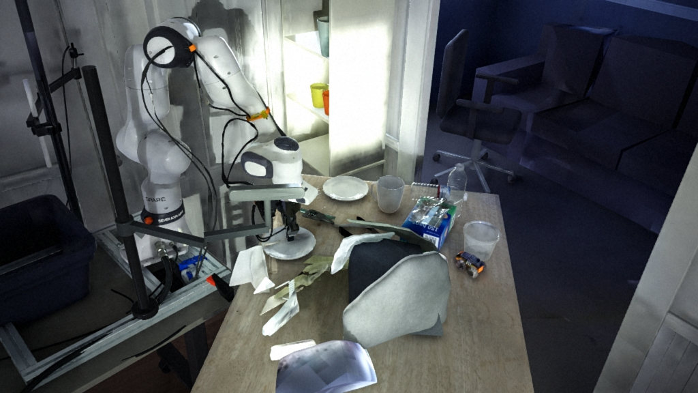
[request] Which one is closer to the lens, the point at 322,55 or the office chair at pixel 474,107, in this image?
[reply] The point at 322,55
[request] How far is the point at 666,282 from where the picture was taken?
[reply] Roughly 4.8ft
[request] Camera distance of the cup at pixel 325,50?
[reply] Roughly 6.2ft
[request] distance from camera to the point at 140,322?
[reply] Roughly 4.7ft
[request] The point at 534,318 — depth?
[reply] Roughly 8.8ft
[request] How far off is the point at 535,344 from whoever took this picture?
[reply] Roughly 8.4ft
